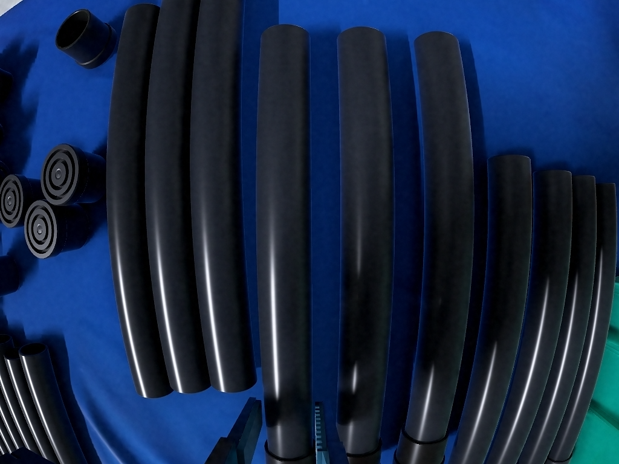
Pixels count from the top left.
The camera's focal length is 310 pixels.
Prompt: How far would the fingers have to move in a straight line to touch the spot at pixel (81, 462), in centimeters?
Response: 20.3cm

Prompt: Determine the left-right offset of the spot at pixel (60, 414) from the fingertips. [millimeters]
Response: 177mm to the left

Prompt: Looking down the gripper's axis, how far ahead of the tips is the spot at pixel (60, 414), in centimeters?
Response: 0.9cm

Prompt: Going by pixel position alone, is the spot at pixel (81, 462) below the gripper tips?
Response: yes

